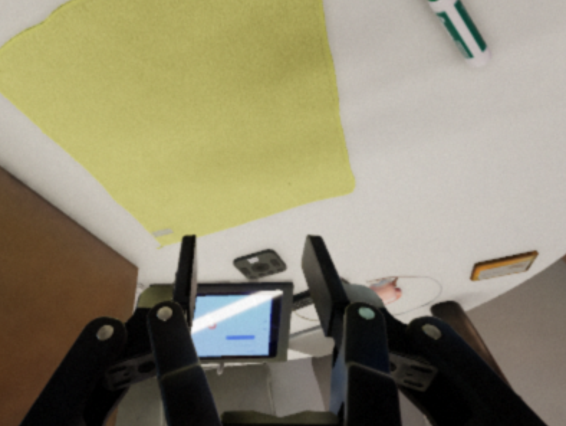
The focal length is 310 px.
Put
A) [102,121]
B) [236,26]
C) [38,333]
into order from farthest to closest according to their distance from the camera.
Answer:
[38,333] → [102,121] → [236,26]

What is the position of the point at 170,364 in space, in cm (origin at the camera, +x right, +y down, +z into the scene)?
(-3.3, 4.1, 8.7)

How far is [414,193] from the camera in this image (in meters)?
0.506

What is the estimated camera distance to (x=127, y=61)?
24.9 cm

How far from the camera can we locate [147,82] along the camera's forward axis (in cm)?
27.0

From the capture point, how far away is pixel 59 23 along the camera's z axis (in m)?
0.209

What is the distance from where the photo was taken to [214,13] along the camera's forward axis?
237mm

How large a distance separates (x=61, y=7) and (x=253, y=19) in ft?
0.537

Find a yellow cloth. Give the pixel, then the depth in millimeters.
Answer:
(219, 51), 264 millimeters

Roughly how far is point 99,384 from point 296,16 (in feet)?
0.940

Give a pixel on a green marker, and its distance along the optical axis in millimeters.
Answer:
(451, 17), 278 millimeters

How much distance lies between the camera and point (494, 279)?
2.673 feet

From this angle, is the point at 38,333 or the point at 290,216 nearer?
the point at 38,333

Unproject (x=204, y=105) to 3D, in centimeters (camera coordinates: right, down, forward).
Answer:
(-8.7, -11.6, 30.7)

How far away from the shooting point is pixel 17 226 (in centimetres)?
32.1

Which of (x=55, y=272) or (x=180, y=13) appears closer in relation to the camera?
(x=180, y=13)

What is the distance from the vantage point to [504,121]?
41.7cm

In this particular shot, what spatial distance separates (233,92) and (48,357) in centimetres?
37.9

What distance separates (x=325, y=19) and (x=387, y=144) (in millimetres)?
187

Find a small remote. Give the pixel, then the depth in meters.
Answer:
(252, 268), 0.598 meters
